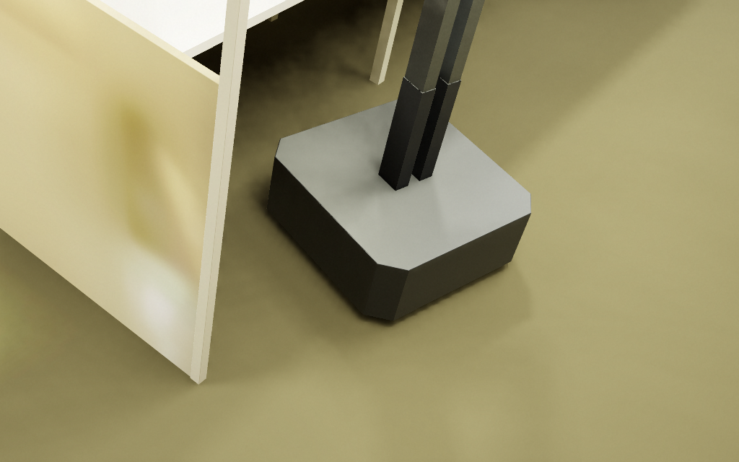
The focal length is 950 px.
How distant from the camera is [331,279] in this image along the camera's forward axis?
2.731 meters

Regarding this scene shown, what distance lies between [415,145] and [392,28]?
860 millimetres

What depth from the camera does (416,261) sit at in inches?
100.46

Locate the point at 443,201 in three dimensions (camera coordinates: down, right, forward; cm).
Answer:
(-8.5, 21.4, 274.8)

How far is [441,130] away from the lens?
268.5 cm

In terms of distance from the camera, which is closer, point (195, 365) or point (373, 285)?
point (195, 365)

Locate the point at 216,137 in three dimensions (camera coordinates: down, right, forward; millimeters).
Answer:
(-185, -304, 1882)

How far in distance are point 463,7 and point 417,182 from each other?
0.575 meters

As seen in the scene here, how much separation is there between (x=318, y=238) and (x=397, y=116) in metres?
0.414

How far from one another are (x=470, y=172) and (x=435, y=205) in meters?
0.206

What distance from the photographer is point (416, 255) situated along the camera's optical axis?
2.568 meters

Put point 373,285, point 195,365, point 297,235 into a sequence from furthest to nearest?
1. point 297,235
2. point 373,285
3. point 195,365

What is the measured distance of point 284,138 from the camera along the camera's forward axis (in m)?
2.818

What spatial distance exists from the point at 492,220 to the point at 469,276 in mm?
190

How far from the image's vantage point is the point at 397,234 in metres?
2.612

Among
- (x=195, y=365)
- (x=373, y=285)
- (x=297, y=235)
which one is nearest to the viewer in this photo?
(x=195, y=365)

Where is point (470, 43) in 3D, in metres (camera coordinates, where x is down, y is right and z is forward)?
(-0.493, 0.265, 2.497)

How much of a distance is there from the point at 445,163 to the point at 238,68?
121.0 centimetres

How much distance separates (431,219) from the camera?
2685 millimetres

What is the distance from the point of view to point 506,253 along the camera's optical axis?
286.5 cm

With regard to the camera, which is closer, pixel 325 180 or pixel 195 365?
pixel 195 365

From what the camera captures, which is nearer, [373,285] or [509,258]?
[373,285]

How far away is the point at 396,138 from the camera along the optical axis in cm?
265.4
